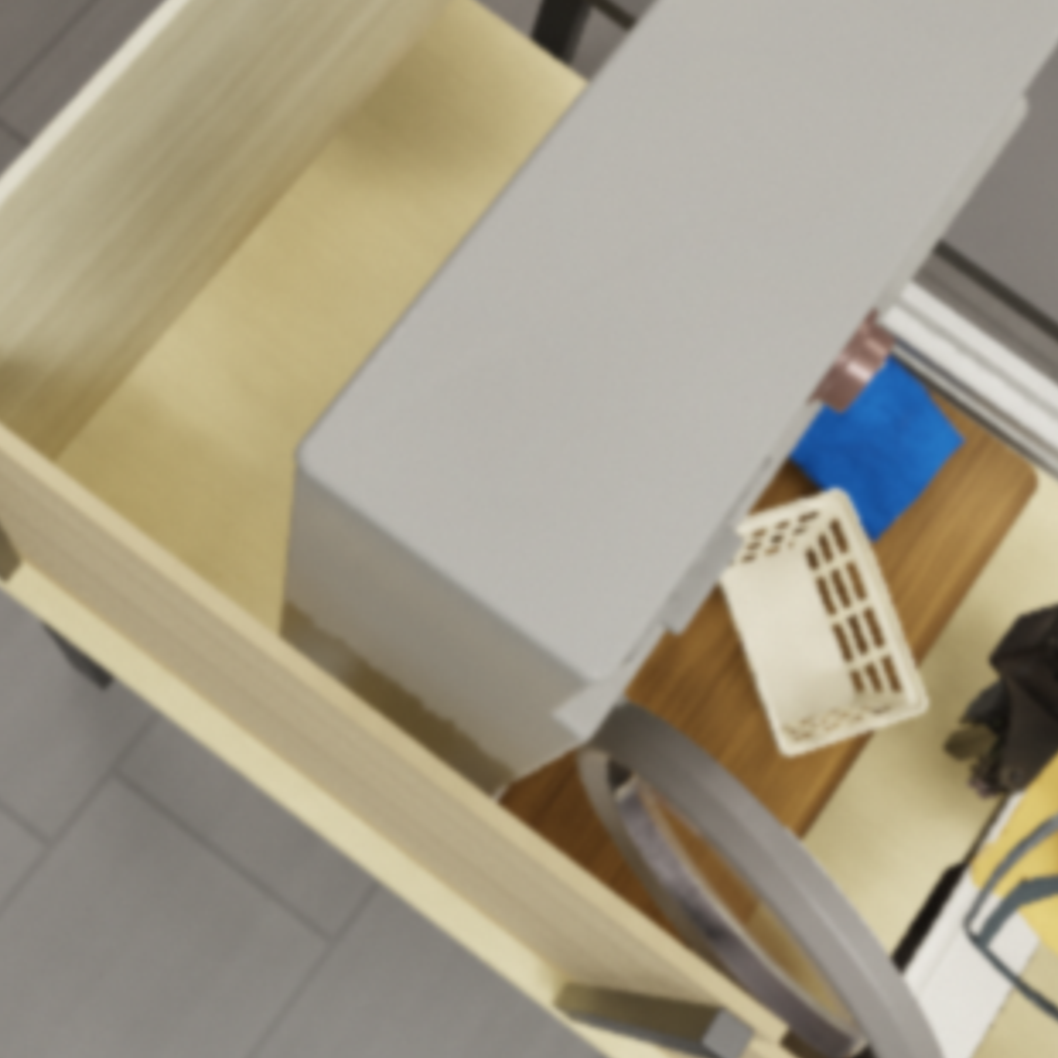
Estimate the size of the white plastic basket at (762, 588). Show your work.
Real size ≈ 14.6 cm
Edge pixels: (776, 509), (855, 733)
Size in pixels = √((855 - 776)² + (733 - 509)²) = 238 px
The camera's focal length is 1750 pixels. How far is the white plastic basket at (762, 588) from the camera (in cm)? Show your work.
Depth = focal length × real size / size in pixels = 1750 × 14.6 / 238 = 107.4 cm
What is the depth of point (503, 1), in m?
2.217
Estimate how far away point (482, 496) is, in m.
0.645
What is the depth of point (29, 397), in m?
1.101
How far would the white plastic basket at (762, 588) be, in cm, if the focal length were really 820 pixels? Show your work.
Depth = focal length × real size / size in pixels = 820 × 14.6 / 238 = 50.3 cm
